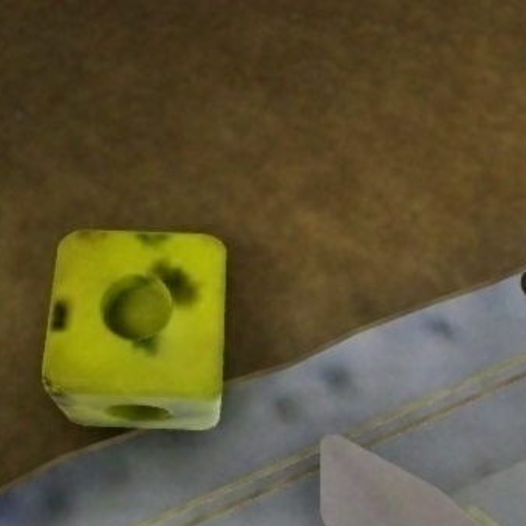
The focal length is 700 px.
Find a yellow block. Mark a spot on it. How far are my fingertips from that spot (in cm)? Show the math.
Where the fingertips would meet: pixel (141, 476), depth ≈ 15.2 cm
Yellow block: pixel (102, 333), depth ≈ 13.9 cm
Forward = object depth - fingertip depth = 13.9 - 15.2 = -1.3 cm
Right of the fingertips ≈ -0.6 cm
Down from the fingertips ≈ -3.2 cm
Straight-line distance = √(forward² + right² + down²) = √((-1.3)² + (-0.6)² + (-3.2)²) = 3.5 cm
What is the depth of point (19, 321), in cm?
17.8
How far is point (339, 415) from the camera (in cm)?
17.2
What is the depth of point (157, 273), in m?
0.144
